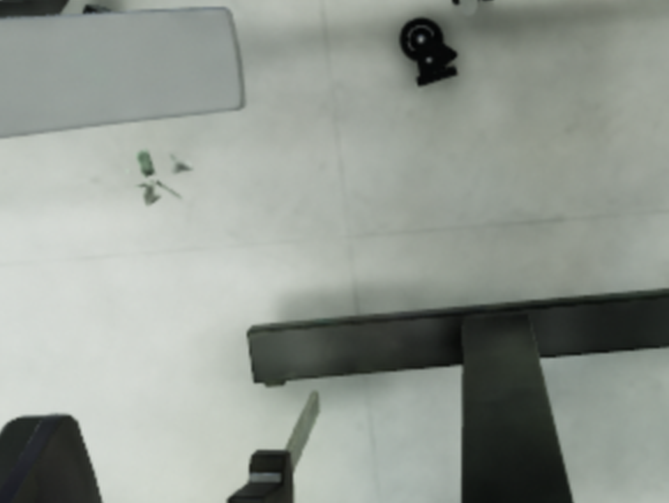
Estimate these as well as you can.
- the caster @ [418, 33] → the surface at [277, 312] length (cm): 39.6
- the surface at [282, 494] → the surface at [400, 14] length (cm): 73.7
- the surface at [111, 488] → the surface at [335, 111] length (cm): 59.8
